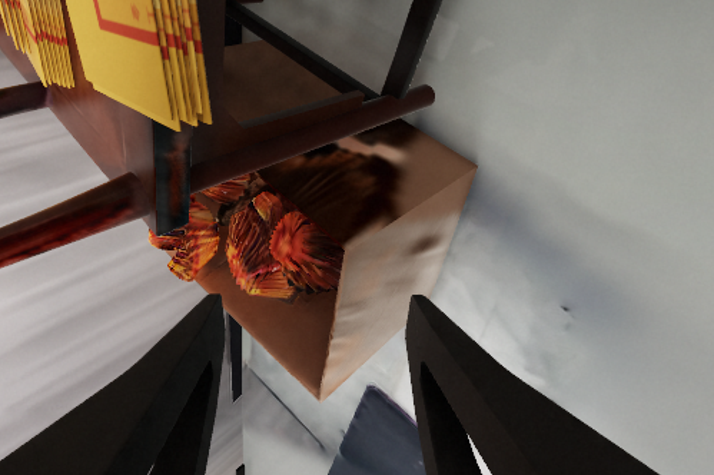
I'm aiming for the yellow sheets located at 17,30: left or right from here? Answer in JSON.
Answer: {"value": "left"}
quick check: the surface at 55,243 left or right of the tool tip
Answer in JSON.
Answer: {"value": "left"}
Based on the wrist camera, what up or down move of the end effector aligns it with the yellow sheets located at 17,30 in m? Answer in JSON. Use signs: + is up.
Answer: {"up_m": 0.006}
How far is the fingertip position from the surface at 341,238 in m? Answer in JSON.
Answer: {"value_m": 0.387}
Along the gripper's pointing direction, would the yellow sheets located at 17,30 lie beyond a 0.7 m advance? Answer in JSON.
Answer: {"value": false}
